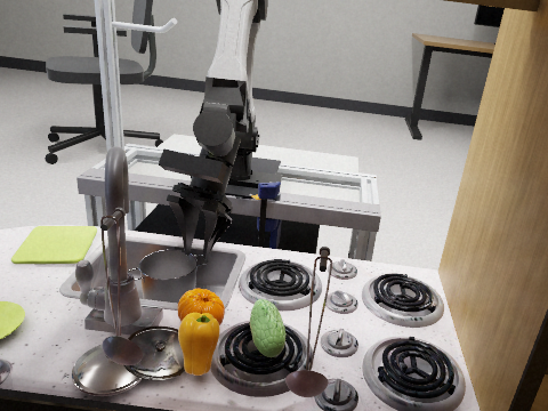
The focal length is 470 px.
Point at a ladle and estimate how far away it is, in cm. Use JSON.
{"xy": [305, 385], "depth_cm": 49.2}
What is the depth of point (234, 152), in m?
0.762
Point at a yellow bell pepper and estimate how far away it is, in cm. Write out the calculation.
Position in the image: (195, 361)
Edges: (199, 312), (199, 375)
Apparent size = 375 - 312 = 63 px
True size: about 7.2 cm
Distance from the camera = focal length * true size / apparent size = 470 * 7.2 / 63 = 53.7 cm
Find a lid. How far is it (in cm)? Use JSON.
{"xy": [112, 381], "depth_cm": 53.0}
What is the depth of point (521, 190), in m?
0.527
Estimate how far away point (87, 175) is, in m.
1.017
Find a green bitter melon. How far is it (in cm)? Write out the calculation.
Position in the image: (266, 331)
Edges: (250, 328), (285, 328)
Apparent size = 285 - 250 = 35 px
True size: about 4.5 cm
Distance from the camera = focal length * true size / apparent size = 470 * 4.5 / 35 = 60.4 cm
